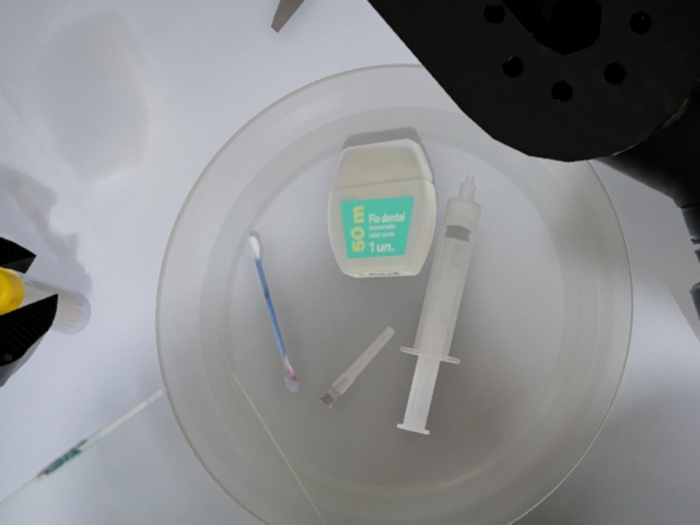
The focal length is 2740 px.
Q: For this image, is the camera closer to the syringe seen at 458,230 or not, when compared with the surface at 448,92? Yes or no?
A: No.
Q: How far is the blue cotton swab seen at 255,255 from where the picture was taken?
A: 4.4 feet.
Q: Tell me the distance from the camera to the knife seen at 283,13.
A: 4.5 feet.
Q: How far does the surface at 51,7 lie from the point of view of this shot?
A: 4.6 feet.
Q: Looking at this photo, what's the depth of the surface at 88,88?
A: 4.6 feet.
Q: how far away is the surface at 105,116 from the camera in this shot
A: 4.5 feet.
Q: Let me know the depth of the surface at 175,451.
A: 4.4 feet.
